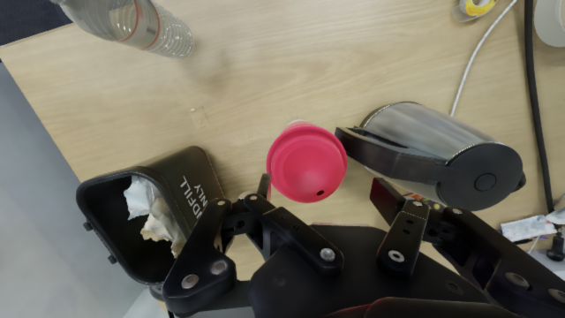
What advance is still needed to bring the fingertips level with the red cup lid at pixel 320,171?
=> About 34 millimeters along the axis.
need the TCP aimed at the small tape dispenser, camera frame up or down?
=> In the picture, up.
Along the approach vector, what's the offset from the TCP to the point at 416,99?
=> 211 millimeters ahead.
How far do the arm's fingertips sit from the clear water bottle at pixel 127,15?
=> About 253 millimeters.
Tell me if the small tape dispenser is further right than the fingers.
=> yes
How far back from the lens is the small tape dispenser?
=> Its depth is about 275 millimeters.
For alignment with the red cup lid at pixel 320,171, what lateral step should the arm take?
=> Around 8 millimeters to the right.
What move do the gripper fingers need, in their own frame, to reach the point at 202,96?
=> It's 194 millimeters to the left, 65 millimeters up and 212 millimeters forward.
